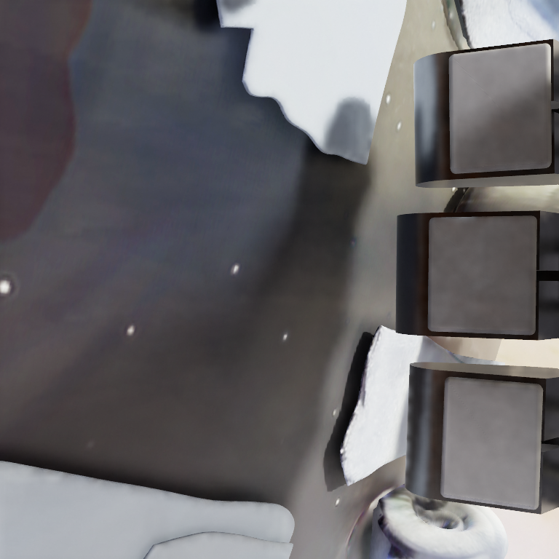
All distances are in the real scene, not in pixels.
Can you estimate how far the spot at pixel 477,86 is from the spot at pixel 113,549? ~126 mm.
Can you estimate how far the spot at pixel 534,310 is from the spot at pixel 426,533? ~115 mm.
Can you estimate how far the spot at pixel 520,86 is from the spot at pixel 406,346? ~98 mm.
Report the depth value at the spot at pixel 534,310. ~135 mm.
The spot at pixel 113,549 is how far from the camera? ~131 mm.
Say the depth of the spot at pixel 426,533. ~216 mm.
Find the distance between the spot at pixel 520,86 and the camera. ~133 mm.
